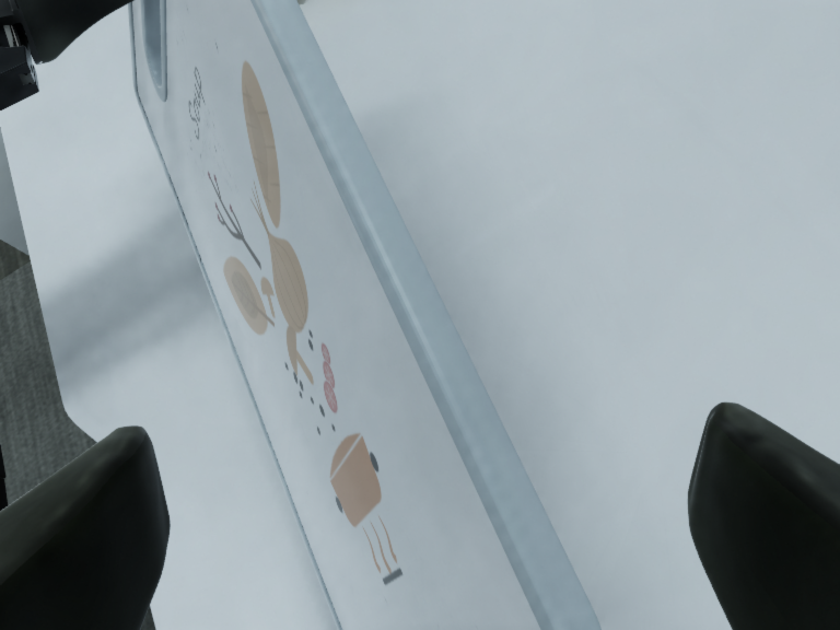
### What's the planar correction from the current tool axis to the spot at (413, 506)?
Left: 0.2 inches / down: 2.9 inches.

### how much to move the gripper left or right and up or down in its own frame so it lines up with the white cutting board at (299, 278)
Left: 1.8 inches / down: 0.9 inches.

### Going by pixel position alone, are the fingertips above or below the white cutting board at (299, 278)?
Below.

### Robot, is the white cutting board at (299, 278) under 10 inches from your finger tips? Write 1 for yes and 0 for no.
1

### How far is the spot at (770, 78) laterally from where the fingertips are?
Right: 7.2 inches.

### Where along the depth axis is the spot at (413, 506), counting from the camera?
9.2 inches.

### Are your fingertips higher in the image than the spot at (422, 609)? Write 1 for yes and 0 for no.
1.

